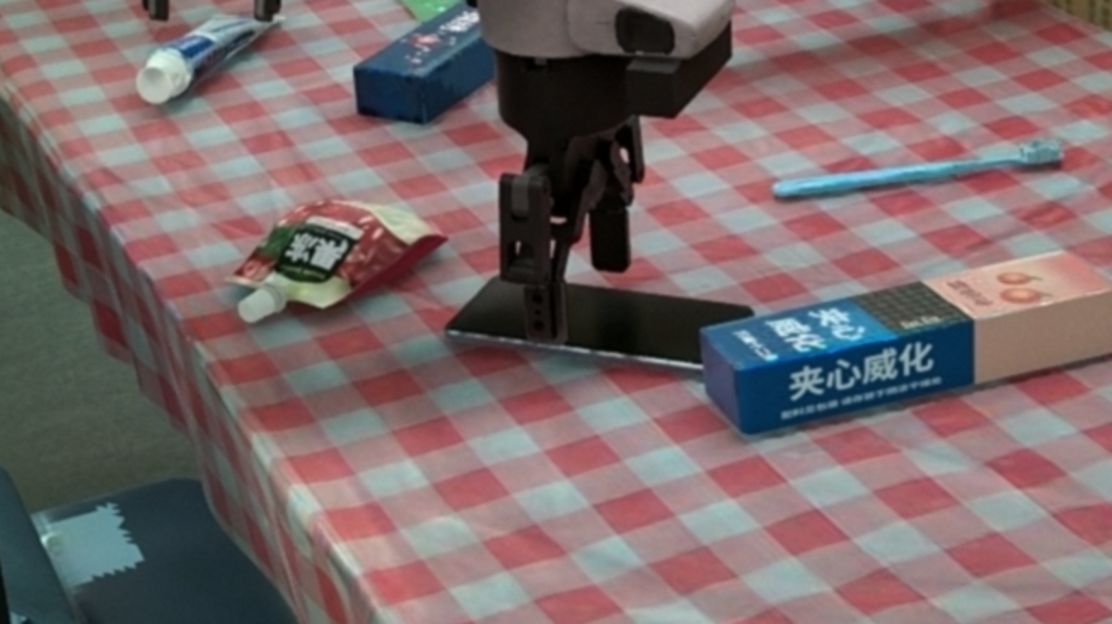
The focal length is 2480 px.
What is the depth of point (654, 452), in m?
1.26
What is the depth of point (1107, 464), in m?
1.22
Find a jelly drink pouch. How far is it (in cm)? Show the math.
Pixel: (369, 237)
Edges: (238, 284), (422, 217)
Size in the image = √((422 - 238)² + (284 - 217)²) = 196 px
Actual size ≈ 11.7 cm
Depth = focal length × actual size / size in the image = 2480 × 11.7 / 196 = 148.0 cm
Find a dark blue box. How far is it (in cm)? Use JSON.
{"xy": [415, 94], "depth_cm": 165.3}
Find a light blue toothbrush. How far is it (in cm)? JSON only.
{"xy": [1032, 152], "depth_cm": 154.2}
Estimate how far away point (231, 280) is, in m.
1.44
